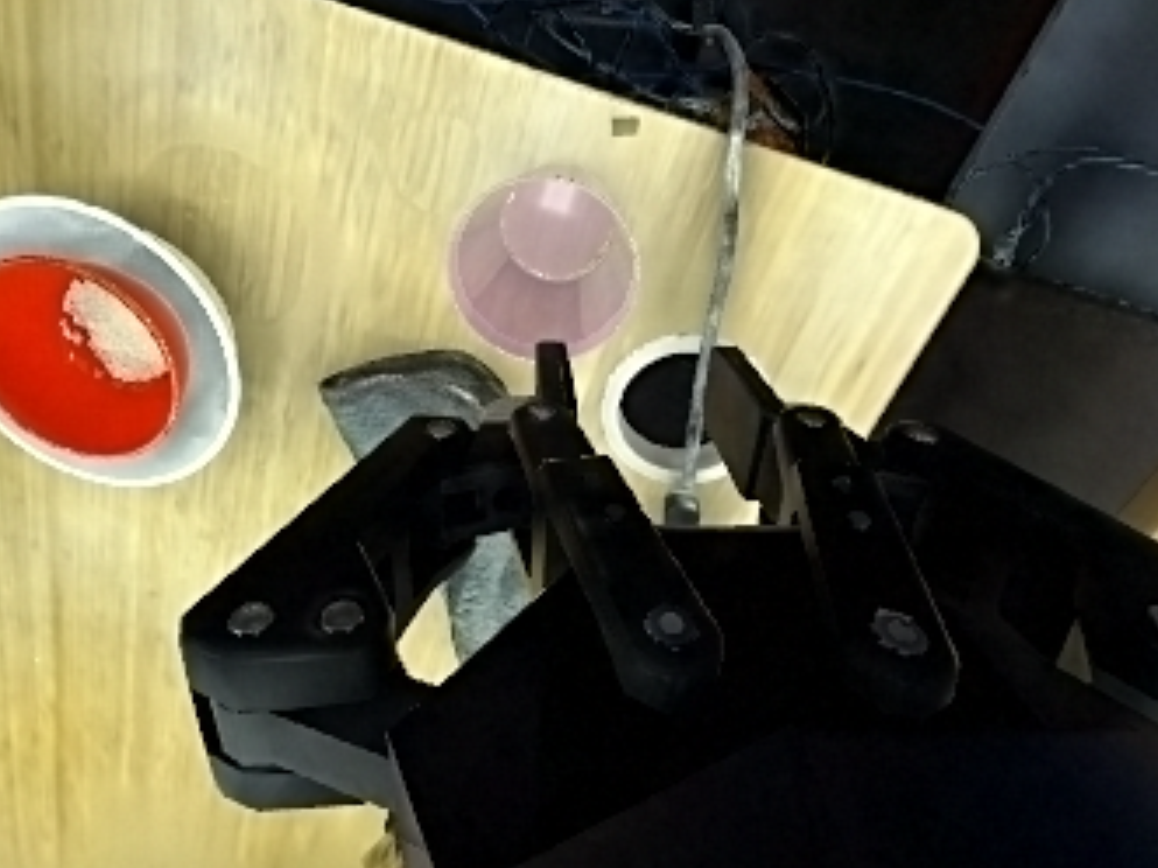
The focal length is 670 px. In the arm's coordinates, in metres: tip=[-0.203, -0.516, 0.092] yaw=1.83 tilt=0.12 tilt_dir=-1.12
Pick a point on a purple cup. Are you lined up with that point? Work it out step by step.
Purple cup: at (554, 211)
Where the gripper would land: (627, 251)
Offset right in the image ~ -0.035 m
Offset up in the image ~ 0.004 m
Image right, in the arm's axes = (cos(yaw), sin(yaw)) = (cos(1.83), sin(1.83)) = (-0.256, 0.967)
Image up, in the arm's axes = (-sin(yaw), cos(yaw)) = (-0.967, -0.256)
Move = offset right * image right + offset up * image up = -0.035 * (-0.256, 0.967) + 0.004 * (-0.967, -0.256) = (0.005, -0.035) m
New position = tip + move = (-0.203, -0.516) + (0.005, -0.035) = (-0.198, -0.551) m
Length of the move = sqrt(0.005**2 + (-0.035)**2) = 0.035 m
Lined up (within 0.02 m)? 0.035 >= 0.02, so no
